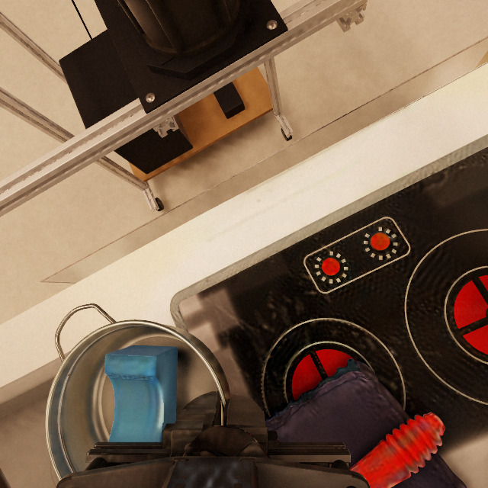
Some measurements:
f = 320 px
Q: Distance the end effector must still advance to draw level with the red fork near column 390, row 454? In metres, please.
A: 0.012 metres
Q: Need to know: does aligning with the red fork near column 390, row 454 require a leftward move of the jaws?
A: no
